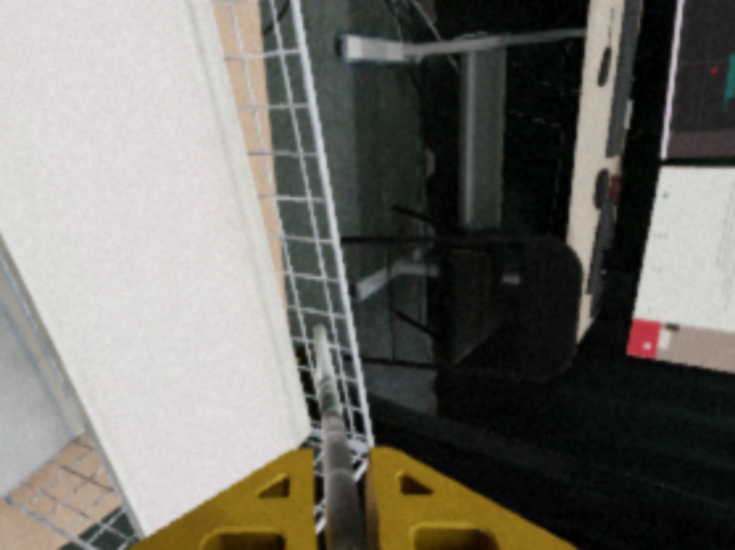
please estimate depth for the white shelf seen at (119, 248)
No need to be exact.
0.3 meters
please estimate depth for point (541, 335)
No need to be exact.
1.8 meters
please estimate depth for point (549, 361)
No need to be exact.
1.8 meters
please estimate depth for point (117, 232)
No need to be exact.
0.3 meters
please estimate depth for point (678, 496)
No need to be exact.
1.6 meters
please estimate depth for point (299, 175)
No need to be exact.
1.8 meters
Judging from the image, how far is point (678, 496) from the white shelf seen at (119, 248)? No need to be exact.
1.7 meters
